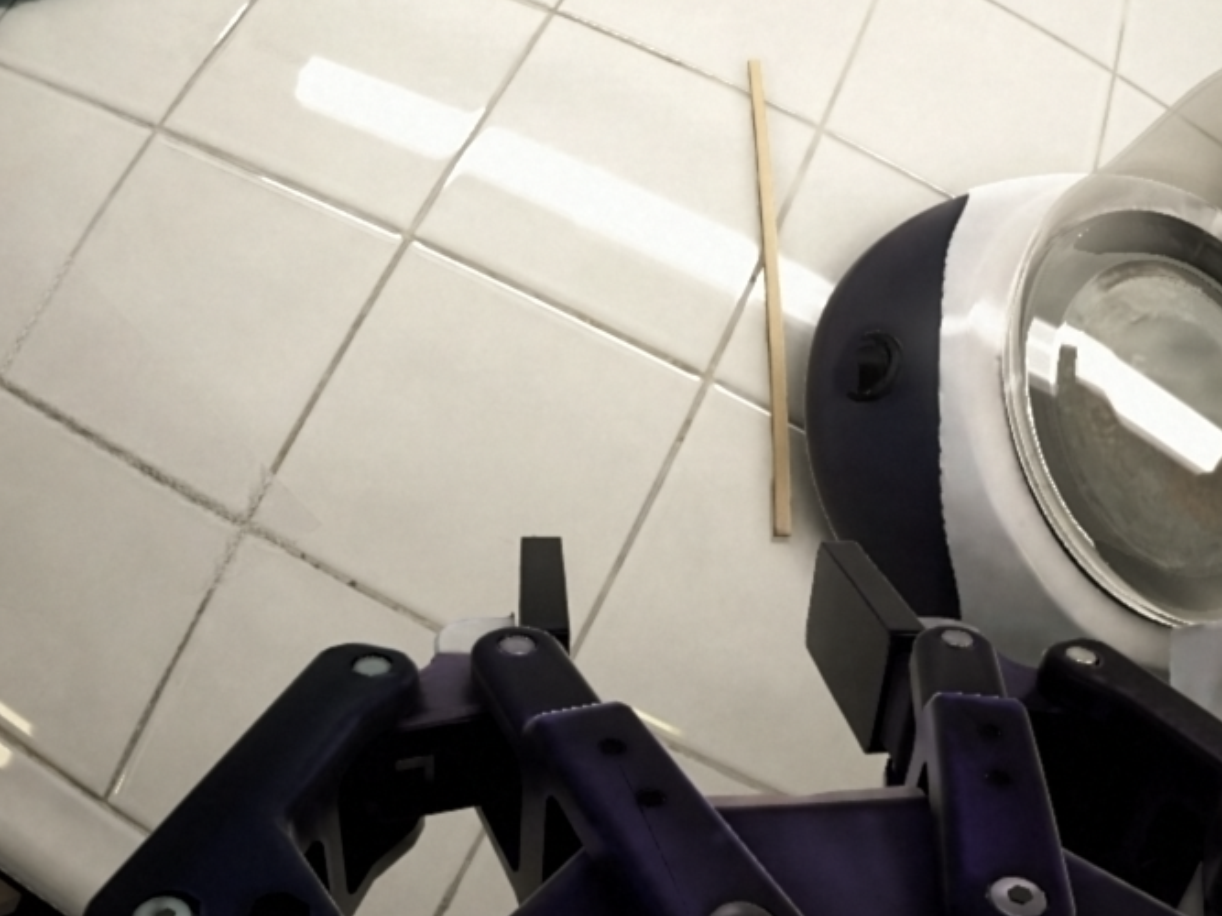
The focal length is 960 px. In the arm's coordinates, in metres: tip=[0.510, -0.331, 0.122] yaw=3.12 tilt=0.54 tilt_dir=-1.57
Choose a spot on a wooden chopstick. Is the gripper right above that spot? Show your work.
Wooden chopstick: at (763, 149)
Going straight down, the gripper lands at: (614, 622)
Offset right in the image ≈ 0.055 m
Offset up in the image ≈ 0.166 m
Image right, in the arm's axes = (cos(yaw), sin(yaw)) = (cos(3.12), sin(3.12)) = (-1.000, 0.022)
Image up, in the arm's axes = (-sin(yaw), cos(yaw)) = (-0.022, -1.000)
Move = offset right · image right + offset up · image up = 0.055 · (-1.000, 0.022) + 0.166 · (-0.022, -1.000) = (-0.059, -0.165) m
New position = tip + move = (0.510, -0.331) + (-0.059, -0.165) = (0.451, -0.496) m
Distance to move = √((-0.059)² + (-0.165)²) = 0.175 m
Lined up (within 0.02 m)? 0.175 ≥ 0.02, so no
